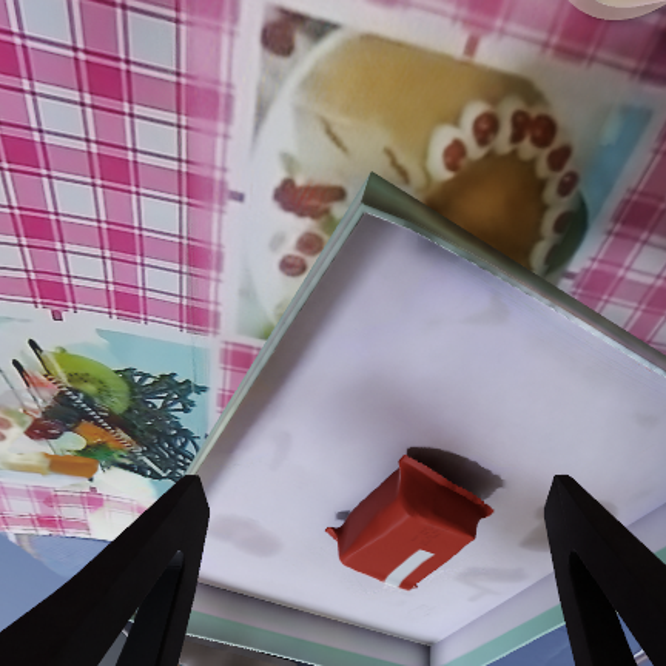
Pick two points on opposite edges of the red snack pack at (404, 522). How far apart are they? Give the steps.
True size ≈ 5.0 cm
Opposite edges: (373, 490), (443, 564)
Size in the image = √((443 - 373)² + (564 - 490)²) = 102 px
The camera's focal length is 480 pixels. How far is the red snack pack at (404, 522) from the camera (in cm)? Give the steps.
Distance = focal length × true size / size in the image = 480 × 5.0 / 102 = 23.5 cm
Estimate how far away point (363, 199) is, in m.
0.129
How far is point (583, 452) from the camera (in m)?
0.232
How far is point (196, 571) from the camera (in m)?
0.103
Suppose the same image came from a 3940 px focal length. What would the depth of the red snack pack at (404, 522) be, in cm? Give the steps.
Distance = focal length × true size / size in the image = 3940 × 5.0 / 102 = 193.1 cm
